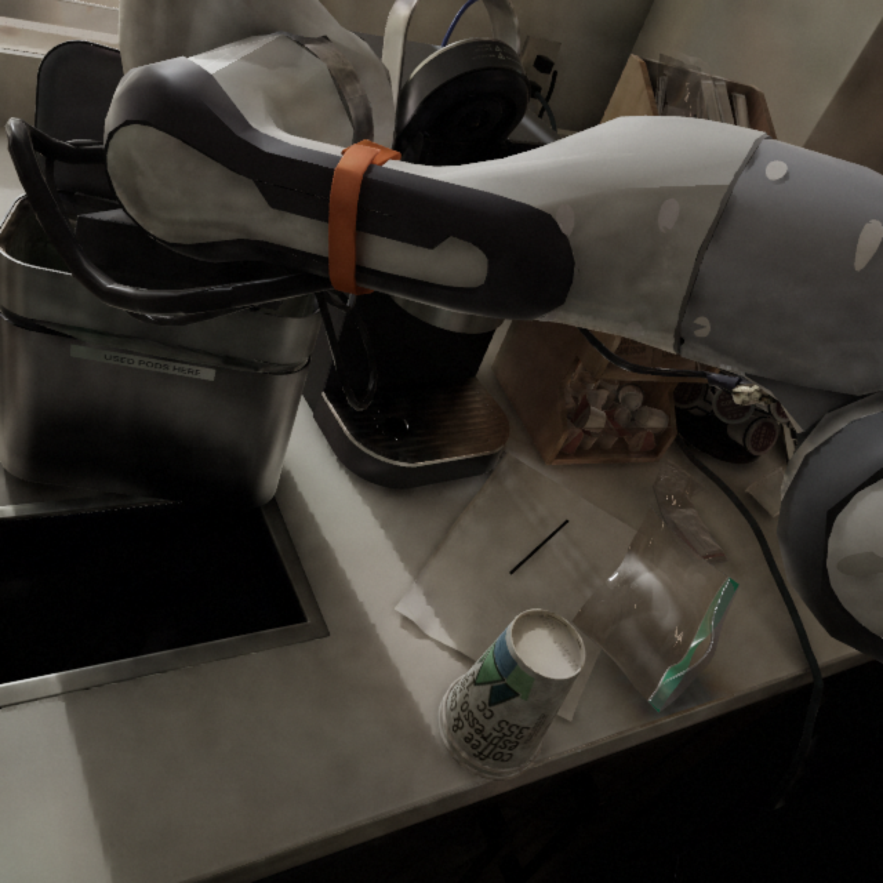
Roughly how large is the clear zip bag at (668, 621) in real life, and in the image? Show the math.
True size ~ 12.3 cm
Opposite edges: (613, 574), (711, 659)
Size in pixels = sqrt((711 - 613)**2 + (659 - 574)**2) = 130 px
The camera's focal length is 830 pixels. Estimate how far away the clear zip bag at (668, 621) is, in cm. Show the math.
Distance = focal length * true size / size in pixels = 830 * 12.3 / 130 = 78.5 cm
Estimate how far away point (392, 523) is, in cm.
81.5
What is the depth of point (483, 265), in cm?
37.4
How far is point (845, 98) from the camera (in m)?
1.18
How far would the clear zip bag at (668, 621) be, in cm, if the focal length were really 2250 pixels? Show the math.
Distance = focal length * true size / size in pixels = 2250 * 12.3 / 130 = 212.9 cm
